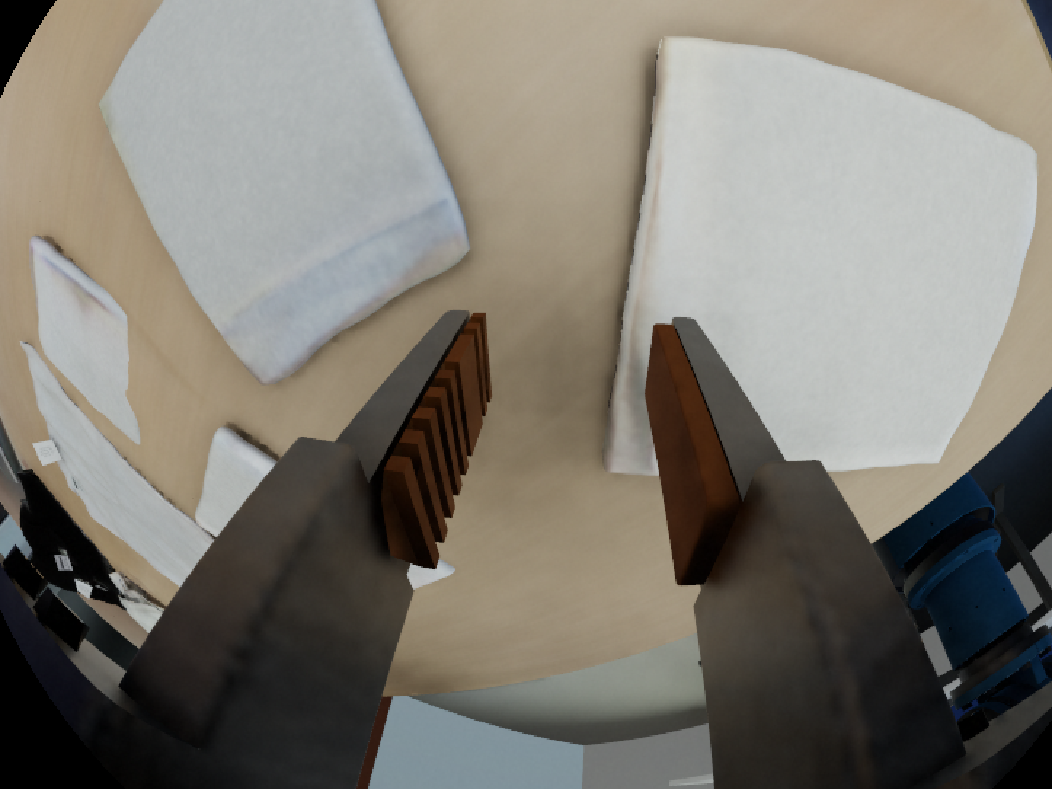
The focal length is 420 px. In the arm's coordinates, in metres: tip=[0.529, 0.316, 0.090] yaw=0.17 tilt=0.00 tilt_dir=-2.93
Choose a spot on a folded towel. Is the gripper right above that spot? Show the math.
Folded towel: at (88, 361)
Where the gripper would land: (577, 259)
Error right in the image ≈ -0.327 m
Error up in the image ≈ -0.051 m
Image right, in the arm's axes = (cos(yaw), sin(yaw)) = (cos(0.17), sin(0.17)) = (0.986, 0.169)
Image up, in the arm's axes = (-sin(yaw), cos(yaw)) = (-0.169, 0.986)
Move = error right × image right + error up × image up = -0.327 × (0.986, 0.169) + (-0.051) × (-0.169, 0.986) = (-0.314, -0.106) m
Target = tip + move = (0.529, 0.316) + (-0.314, -0.106) = (0.215, 0.210) m
Distance to move = √((-0.314)² + (-0.106)²) = 0.331 m
Lined up (within 0.02 m)? 0.331 ≥ 0.02, so no
